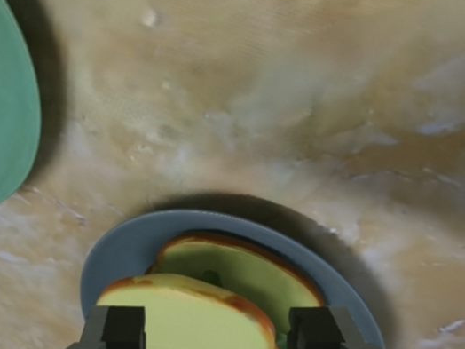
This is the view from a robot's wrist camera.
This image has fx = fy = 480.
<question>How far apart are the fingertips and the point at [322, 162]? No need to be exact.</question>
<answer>11 cm</answer>
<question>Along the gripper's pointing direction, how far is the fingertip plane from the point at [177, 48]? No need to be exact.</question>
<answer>11 cm</answer>
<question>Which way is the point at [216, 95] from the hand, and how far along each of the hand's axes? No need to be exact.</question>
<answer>right 1 cm; up 5 cm; forward 11 cm</answer>
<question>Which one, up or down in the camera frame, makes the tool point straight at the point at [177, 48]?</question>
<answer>up</answer>
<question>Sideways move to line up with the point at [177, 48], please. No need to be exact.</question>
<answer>left 1 cm</answer>
